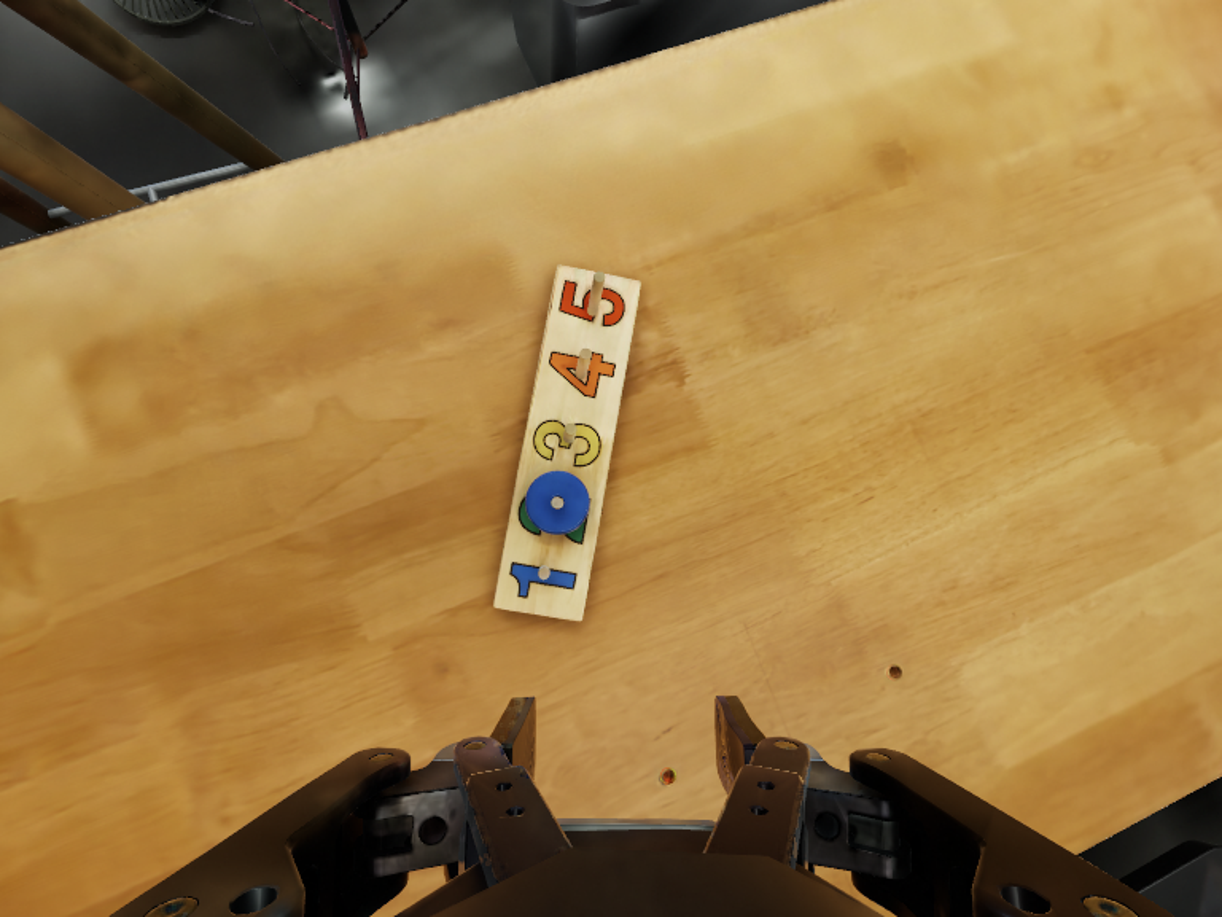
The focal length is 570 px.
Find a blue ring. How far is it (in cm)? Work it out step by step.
Position in the image: (533, 507)
Opposite edges: (525, 503), (590, 503)
Span in pixels = 590 - 525 = 65 px
True span ~ 3.8 cm
Distance = focal length * true span / span in pixels = 570 * 3.8 / 65 = 33.3 cm
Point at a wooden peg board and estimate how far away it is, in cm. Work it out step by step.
Position in the image: (567, 358)
Opposite edges: (537, 614), (598, 270)
Span in pixels = sqrt((598 - 537)**2 + (614 - 270)**2) = 349 px
True span ~ 20.0 cm
Distance = focal length * true span / span in pixels = 570 * 20.0 / 349 = 32.7 cm
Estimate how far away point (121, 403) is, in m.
0.34
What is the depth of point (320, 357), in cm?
35.2
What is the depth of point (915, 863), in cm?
11.8
